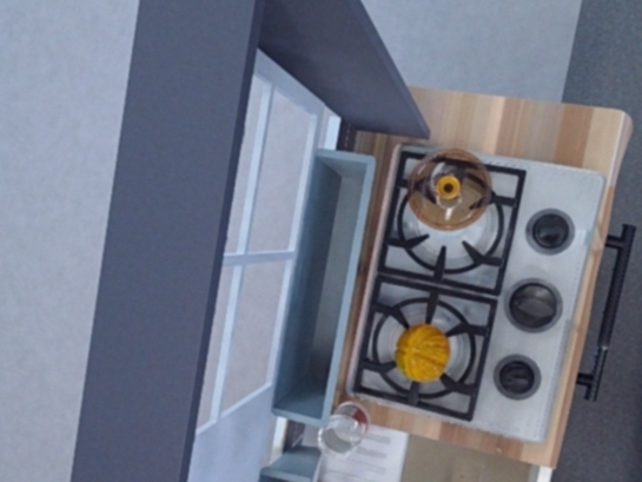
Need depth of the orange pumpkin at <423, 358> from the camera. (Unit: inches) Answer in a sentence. It's about 29.3 inches away.
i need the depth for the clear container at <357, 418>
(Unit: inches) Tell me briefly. Roughly 30.5 inches from the viewpoint.
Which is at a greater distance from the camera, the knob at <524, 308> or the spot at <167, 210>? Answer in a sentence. That would be the knob at <524, 308>.
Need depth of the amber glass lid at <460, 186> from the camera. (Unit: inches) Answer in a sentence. That's 29.8 inches.
